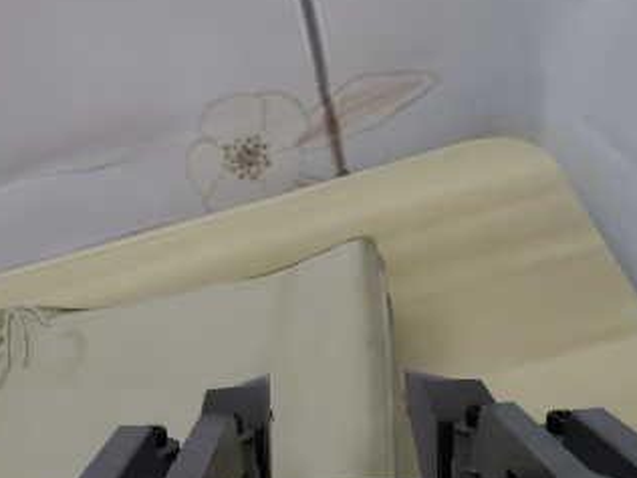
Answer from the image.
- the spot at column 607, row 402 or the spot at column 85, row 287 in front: the spot at column 607, row 402
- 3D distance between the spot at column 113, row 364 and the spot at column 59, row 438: 29 mm
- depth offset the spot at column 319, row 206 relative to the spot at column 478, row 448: 238 mm
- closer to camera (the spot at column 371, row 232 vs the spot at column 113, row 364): the spot at column 113, row 364
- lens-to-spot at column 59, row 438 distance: 290 mm
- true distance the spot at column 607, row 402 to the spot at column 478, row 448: 154 mm
